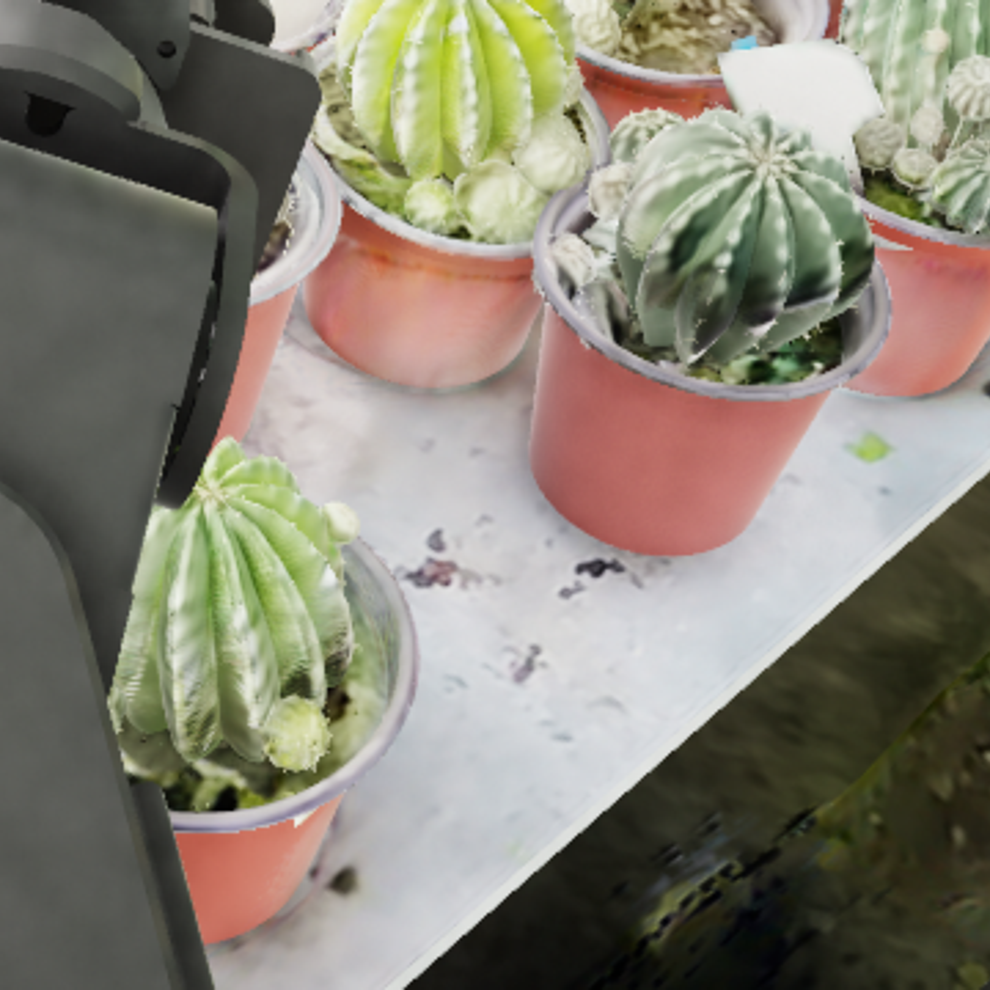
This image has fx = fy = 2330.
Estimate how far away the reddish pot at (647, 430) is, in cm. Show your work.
Actual size ≈ 10.9 cm
Opposite edges: (542, 326), (888, 332)
Size in pixels = √((888 - 542)² + (332 - 326)²) = 346 px
Distance = focal length × actual size / size in pixels = 2330 × 10.9 / 346 = 73.4 cm
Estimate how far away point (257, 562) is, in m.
0.585
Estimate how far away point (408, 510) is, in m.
0.791
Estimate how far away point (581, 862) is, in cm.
125.2
